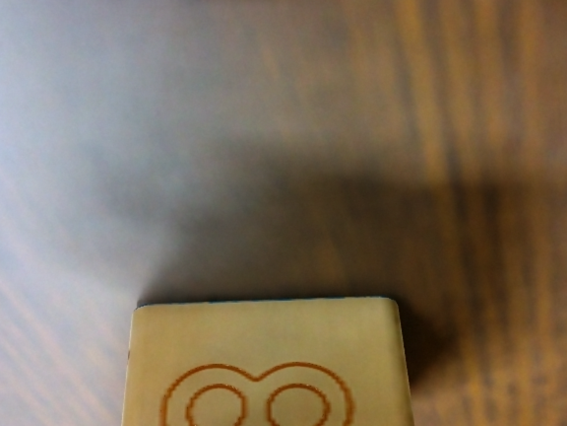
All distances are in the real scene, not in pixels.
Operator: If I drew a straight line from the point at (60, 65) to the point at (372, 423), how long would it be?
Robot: Around 45 mm.
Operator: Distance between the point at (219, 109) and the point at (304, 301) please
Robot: About 28 mm, straight-line.
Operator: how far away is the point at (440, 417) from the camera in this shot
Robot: 123 mm.
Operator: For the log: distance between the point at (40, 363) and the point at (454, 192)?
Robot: I get 54 mm.
